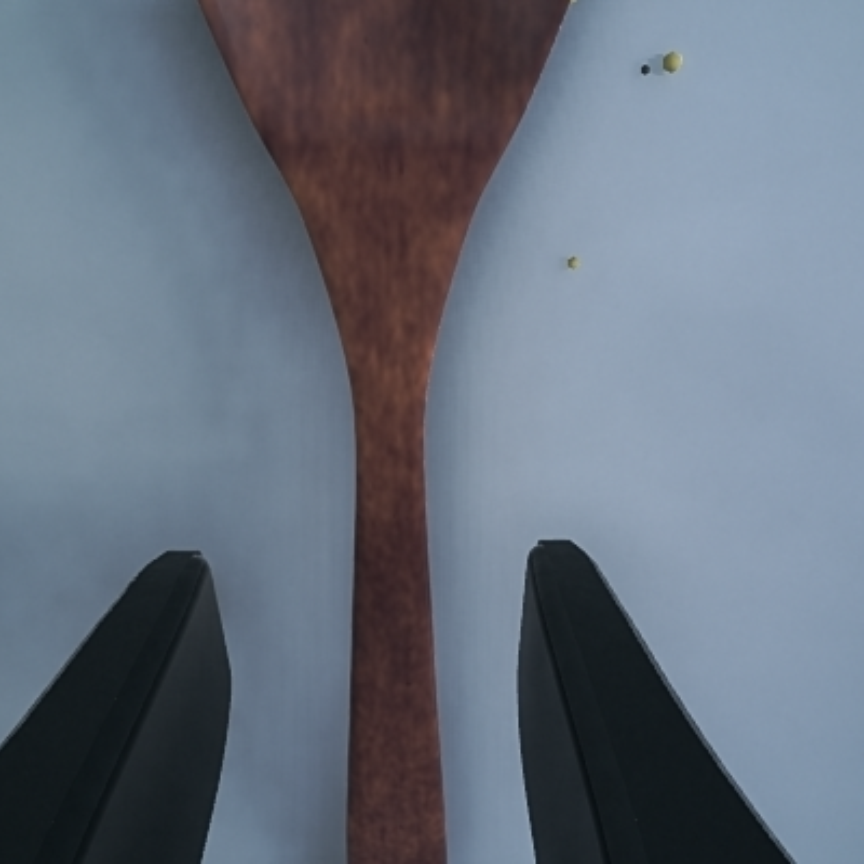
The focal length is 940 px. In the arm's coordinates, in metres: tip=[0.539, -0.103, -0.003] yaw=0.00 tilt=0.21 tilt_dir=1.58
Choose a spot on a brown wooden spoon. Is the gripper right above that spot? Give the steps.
Brown wooden spoon: pixel (413, 130)
Going straight down, the gripper lands at: (379, 536)
Gap right in the image ≈ 0.004 m
Gap up in the image ≈ 0.045 m
Image right, in the arm's axes = (cos(yaw), sin(yaw)) = (cos(0.00), sin(0.00)) = (1.000, 0.000)
Image up, in the arm's axes = (-sin(yaw), cos(yaw)) = (0.000, 1.000)
Move = gap right × image right + gap up × image up = 0.004 × (1.000, 0.000) + 0.045 × (0.000, 1.000) = (0.004, 0.045) m
New position = tip + move = (0.539, -0.103) + (0.004, 0.045) = (0.543, -0.058) m
Distance to move = √(0.004² + 0.045²) = 0.045 m
Lined up (within 0.02 m)? 0.045 ≥ 0.02, so no
